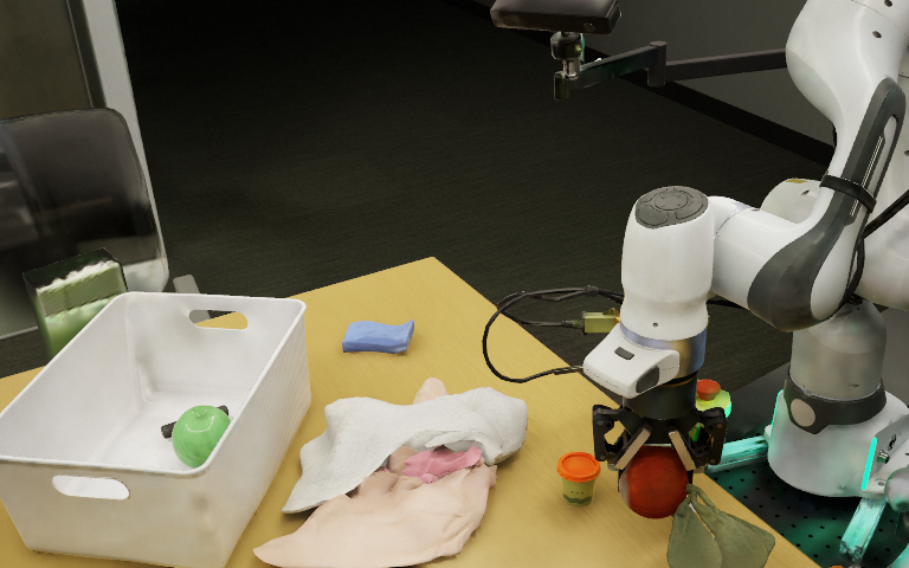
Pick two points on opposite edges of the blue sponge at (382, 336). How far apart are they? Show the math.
Physical size ≈ 10.7 cm
Opposite edges: (344, 338), (411, 336)
Size in pixels = √((411 − 344)² + (338 − 336)²) = 67 px
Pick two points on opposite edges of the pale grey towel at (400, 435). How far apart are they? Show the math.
Physical size ≈ 30.3 cm
Opposite edges: (300, 460), (526, 405)
Size in pixels = √((526 − 300)² + (460 − 405)²) = 233 px
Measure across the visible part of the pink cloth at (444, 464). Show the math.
Physical size ≈ 9.2 cm
Opposite edges: (403, 469), (478, 461)
Size in pixels = √((478 − 403)² + (469 − 461)²) = 75 px
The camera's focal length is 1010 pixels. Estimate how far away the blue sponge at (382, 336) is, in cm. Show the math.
Distance from the camera = focal length × physical size / size in pixels = 1010 × 10.7 / 67 = 161.3 cm
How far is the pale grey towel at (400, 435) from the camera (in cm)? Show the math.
Distance from the camera = focal length × physical size / size in pixels = 1010 × 30.3 / 233 = 131.3 cm
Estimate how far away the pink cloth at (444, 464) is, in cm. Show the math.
Distance from the camera = focal length × physical size / size in pixels = 1010 × 9.2 / 75 = 123.9 cm
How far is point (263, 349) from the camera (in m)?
1.436
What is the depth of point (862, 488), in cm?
129.5
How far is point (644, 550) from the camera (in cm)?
115.6
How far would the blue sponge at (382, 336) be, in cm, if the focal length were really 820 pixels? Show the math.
Distance from the camera = focal length × physical size / size in pixels = 820 × 10.7 / 67 = 131.0 cm
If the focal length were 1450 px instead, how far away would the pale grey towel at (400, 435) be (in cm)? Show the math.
Distance from the camera = focal length × physical size / size in pixels = 1450 × 30.3 / 233 = 188.6 cm
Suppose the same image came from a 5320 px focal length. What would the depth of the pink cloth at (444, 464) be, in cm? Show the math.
Distance from the camera = focal length × physical size / size in pixels = 5320 × 9.2 / 75 = 652.6 cm
